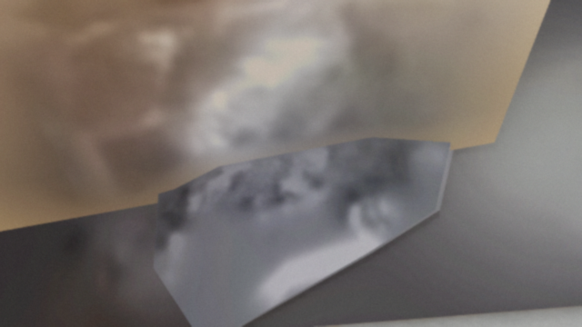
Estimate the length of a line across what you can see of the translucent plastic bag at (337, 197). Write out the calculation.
True span ≈ 31.4 cm
Edge pixels: (160, 278), (450, 146)
Span in pixels = √((450 - 160)² + (278 - 146)²) = 319 px
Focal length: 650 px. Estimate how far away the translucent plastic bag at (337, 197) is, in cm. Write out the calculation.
Depth = focal length · true span / span in pixels = 650 · 31.4 / 319 = 64.0 cm
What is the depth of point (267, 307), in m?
0.60
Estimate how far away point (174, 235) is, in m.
0.61
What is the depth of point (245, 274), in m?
0.60
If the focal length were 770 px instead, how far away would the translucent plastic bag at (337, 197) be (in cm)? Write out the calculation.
Depth = focal length · true span / span in pixels = 770 · 31.4 / 319 = 75.8 cm
